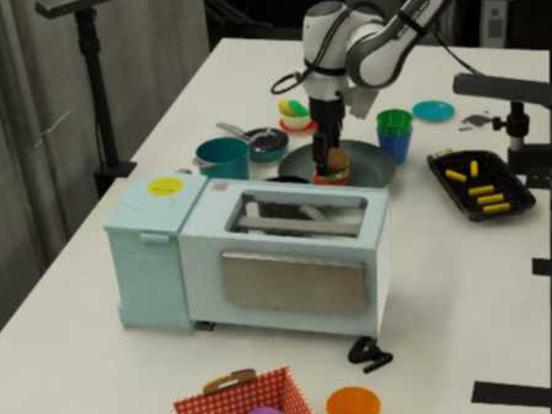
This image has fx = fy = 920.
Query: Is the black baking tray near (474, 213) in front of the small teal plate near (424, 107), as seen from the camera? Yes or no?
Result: yes
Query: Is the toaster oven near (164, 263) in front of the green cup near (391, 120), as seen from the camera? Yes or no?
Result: yes
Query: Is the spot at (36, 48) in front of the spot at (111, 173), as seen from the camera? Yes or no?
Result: no
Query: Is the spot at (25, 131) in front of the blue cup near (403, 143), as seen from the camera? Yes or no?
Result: no
